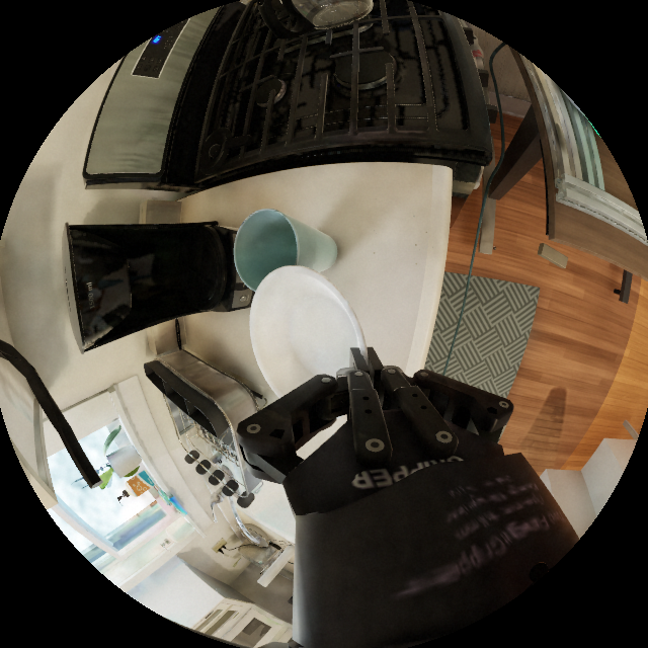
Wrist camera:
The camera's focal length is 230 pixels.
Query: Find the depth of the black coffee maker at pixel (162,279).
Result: About 15.8 inches.
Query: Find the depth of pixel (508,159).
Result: About 16.2 inches.
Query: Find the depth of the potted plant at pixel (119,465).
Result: About 15.4 inches.
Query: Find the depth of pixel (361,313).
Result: About 12.9 inches.
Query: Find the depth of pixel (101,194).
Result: About 11.4 inches.
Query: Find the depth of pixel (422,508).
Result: About 1.1 inches.
